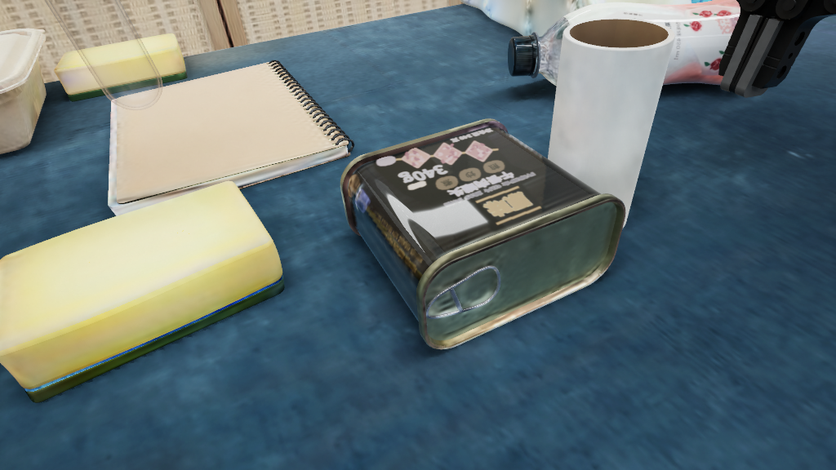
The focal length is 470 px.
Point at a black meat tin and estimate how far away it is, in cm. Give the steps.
Location: (460, 209)
Edges: (379, 264), (572, 175)
Span in the image = sqrt((572 - 379)^2 + (264 - 175)^2) = 213 px
True span: about 9.3 cm
Distance = focal length * true span / span in the image = 470 * 9.3 / 213 = 20.5 cm
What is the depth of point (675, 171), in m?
0.29
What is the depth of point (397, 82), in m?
0.43
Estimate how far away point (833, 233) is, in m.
0.24
